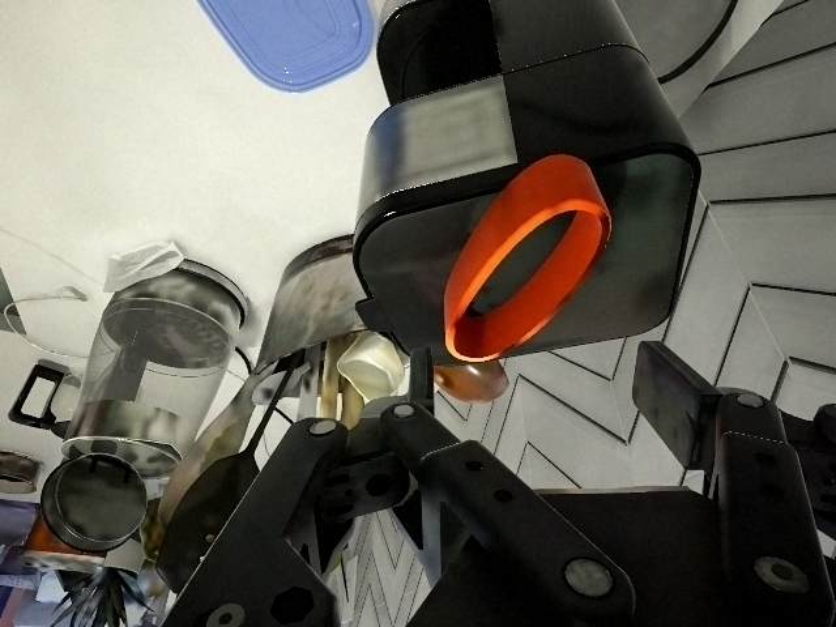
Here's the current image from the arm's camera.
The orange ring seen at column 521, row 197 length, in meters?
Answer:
0.106 m
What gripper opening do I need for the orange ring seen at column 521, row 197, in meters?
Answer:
0.052 m
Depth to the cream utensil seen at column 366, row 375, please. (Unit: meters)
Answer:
0.518 m
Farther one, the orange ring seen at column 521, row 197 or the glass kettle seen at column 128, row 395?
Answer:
the glass kettle
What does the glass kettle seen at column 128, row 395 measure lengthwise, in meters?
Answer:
0.306 m
